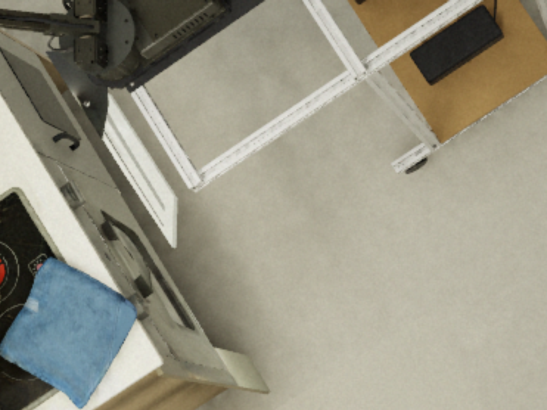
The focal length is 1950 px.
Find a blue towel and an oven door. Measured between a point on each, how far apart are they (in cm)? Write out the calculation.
Blue towel: at (67, 350), depth: about 267.3 cm
Oven door: at (117, 238), depth: about 283.8 cm
Gap across the image: about 17.6 cm
Depth gap = 283.8 - 267.3 = 16.5 cm
Total distance = sqrt(gap across the image^2 + depth gap^2) = sqrt(17.6^2 + 16.5^2) = 24.1 cm
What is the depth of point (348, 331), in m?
3.249
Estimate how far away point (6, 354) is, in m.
2.693
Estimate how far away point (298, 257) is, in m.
3.285
